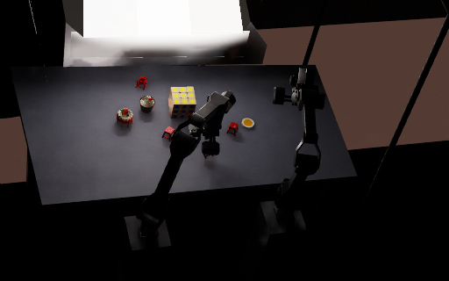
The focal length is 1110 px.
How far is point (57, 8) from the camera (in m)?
4.113
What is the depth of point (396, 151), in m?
5.288
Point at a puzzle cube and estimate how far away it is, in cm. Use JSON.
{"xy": [181, 110], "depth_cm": 417.7}
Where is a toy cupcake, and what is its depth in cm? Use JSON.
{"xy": [145, 105], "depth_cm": 417.0}
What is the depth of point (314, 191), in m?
5.059
